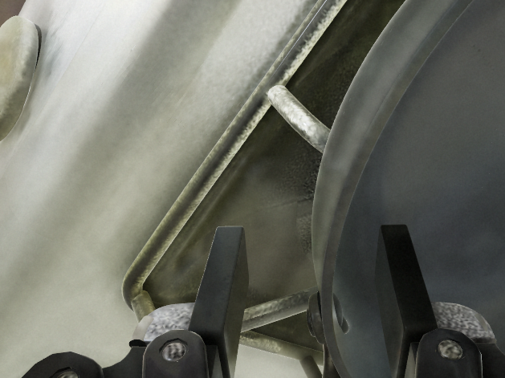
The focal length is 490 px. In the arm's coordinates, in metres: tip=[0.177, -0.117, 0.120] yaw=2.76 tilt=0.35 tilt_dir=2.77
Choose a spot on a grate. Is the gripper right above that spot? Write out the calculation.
Grate: at (322, 17)
Where the gripper would land: (251, 145)
Gap right in the picture ≈ 0.026 m
Gap up in the picture ≈ 0.049 m
Picture right, in the arm's axes = (cos(yaw), sin(yaw)) = (cos(2.76), sin(2.76)) = (-0.928, 0.372)
Picture up, in the arm's axes = (-sin(yaw), cos(yaw)) = (-0.372, -0.928)
Move = gap right · picture right + gap up · picture up = 0.026 · (-0.928, 0.372) + 0.049 · (-0.372, -0.928) = (-0.042, -0.036) m
Goal = tip + move = (0.177, -0.117) + (-0.042, -0.036) = (0.135, -0.153) m
Length of the move = √((-0.042)² + (-0.036)²) = 0.055 m
Lined up (within 0.02 m)? 0.055 ≥ 0.02, so no
